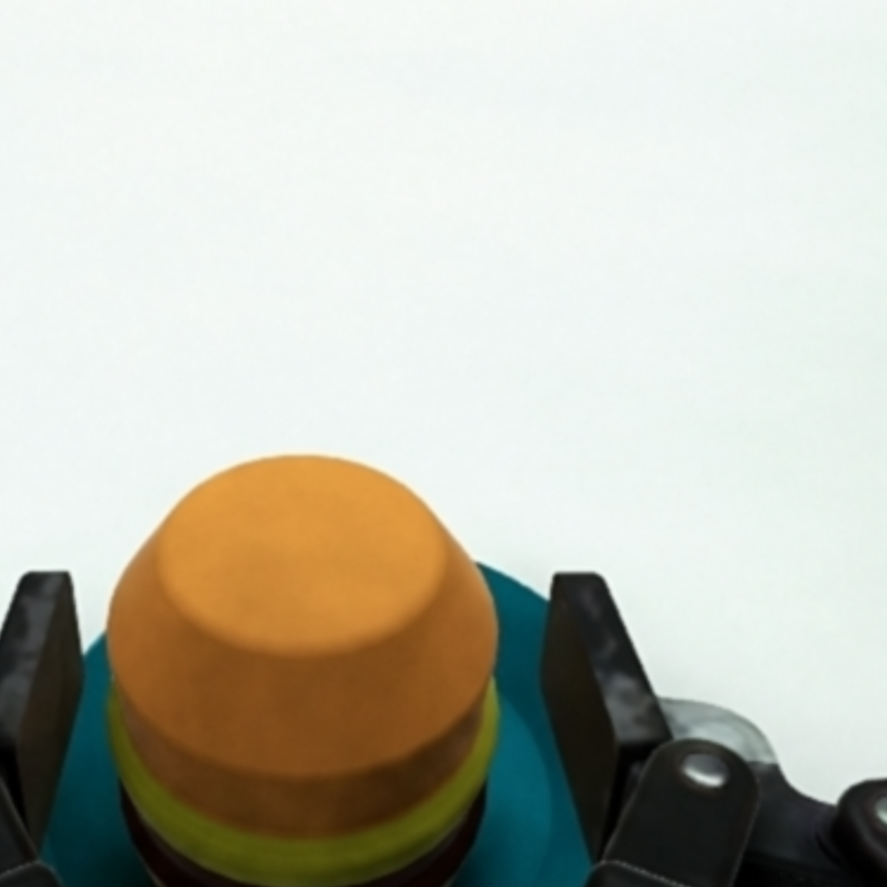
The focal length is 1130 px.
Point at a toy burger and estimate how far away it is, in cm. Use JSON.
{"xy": [347, 767], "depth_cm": 12.6}
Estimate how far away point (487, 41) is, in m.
0.445
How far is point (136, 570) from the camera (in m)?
0.141
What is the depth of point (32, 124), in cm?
38.6
